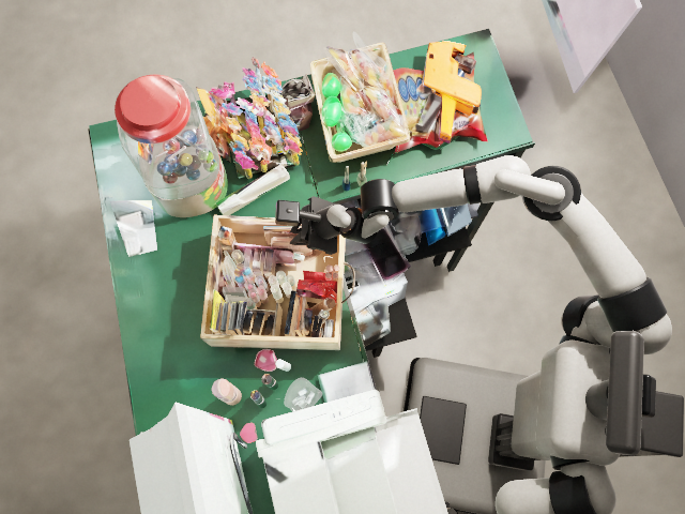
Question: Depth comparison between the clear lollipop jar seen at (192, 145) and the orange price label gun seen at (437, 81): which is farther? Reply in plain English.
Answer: The orange price label gun is deeper.

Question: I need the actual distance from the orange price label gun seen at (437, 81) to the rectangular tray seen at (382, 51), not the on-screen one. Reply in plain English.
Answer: Best guess: 0.5 ft.

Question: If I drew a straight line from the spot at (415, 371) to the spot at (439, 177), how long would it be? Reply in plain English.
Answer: It's about 4.2 ft.

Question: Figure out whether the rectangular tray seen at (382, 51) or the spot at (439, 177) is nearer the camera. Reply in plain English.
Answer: The spot at (439, 177), I think.

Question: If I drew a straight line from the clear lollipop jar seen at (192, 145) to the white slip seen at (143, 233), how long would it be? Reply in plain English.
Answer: Roughly 1.1 ft.

